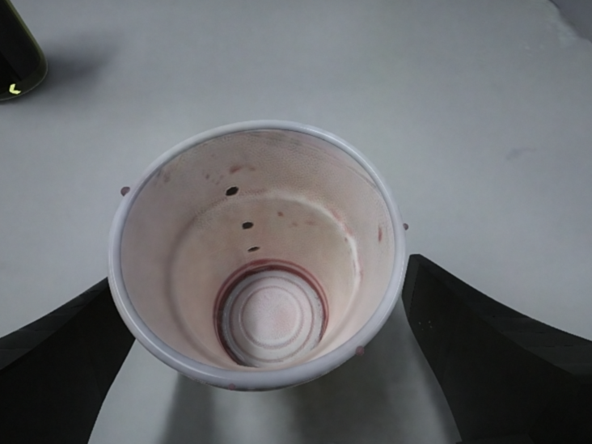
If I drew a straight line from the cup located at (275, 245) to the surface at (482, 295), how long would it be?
about 3.3 inches

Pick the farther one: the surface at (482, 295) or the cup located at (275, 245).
the cup located at (275, 245)

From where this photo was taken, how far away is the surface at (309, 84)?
about 9.9 inches

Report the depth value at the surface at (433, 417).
about 5.6 inches

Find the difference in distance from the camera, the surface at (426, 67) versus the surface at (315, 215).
about 5.7 inches

